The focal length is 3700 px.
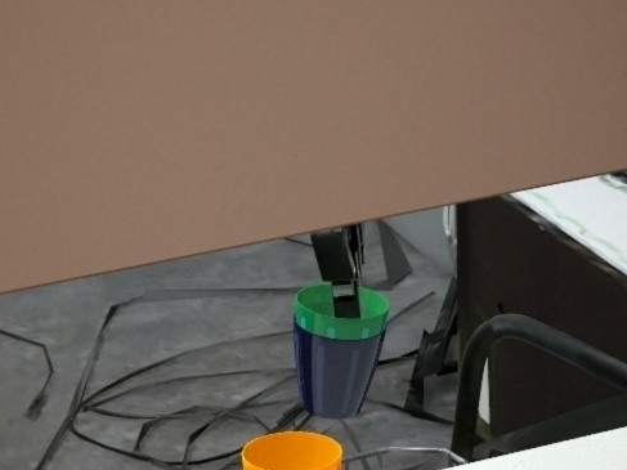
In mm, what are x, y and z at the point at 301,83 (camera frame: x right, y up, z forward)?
(-7, 86, 2091)

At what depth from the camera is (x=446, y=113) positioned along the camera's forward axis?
2.141m

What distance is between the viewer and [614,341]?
467.2cm

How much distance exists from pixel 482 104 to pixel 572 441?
0.953 meters

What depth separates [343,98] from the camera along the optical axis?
2.107 m

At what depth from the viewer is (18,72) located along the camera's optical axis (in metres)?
2.009

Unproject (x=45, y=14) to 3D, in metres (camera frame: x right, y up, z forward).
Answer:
(-0.145, 0.119, 2.006)

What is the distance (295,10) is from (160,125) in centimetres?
10.0

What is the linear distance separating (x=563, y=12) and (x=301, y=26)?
170 mm

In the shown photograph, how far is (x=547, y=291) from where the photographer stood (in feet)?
15.898

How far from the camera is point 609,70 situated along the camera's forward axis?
7.162ft

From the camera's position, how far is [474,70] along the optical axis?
214.1 cm

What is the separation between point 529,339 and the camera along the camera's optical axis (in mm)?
3800

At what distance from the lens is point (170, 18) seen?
204.1 cm

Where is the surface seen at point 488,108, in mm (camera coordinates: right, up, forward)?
(102, 73, 2153)
